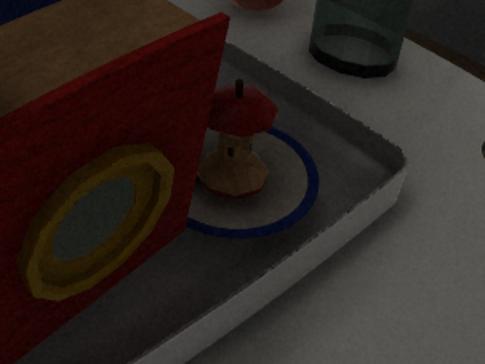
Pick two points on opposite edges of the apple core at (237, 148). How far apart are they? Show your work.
Physical size ≈ 6.0 cm
Endpoints: (227, 196), (251, 86)
Apparent size = sqrt((251 - 227)^2 + (196 - 86)^2) = 113 px
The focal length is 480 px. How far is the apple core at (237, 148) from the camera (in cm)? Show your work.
Depth = focal length * physical size / apparent size = 480 * 6.0 / 113 = 25.5 cm
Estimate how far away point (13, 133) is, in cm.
10.2
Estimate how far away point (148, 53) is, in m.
0.121
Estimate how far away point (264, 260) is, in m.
0.245
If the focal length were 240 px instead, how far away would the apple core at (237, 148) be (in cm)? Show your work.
Depth = focal length * physical size / apparent size = 240 * 6.0 / 113 = 12.7 cm
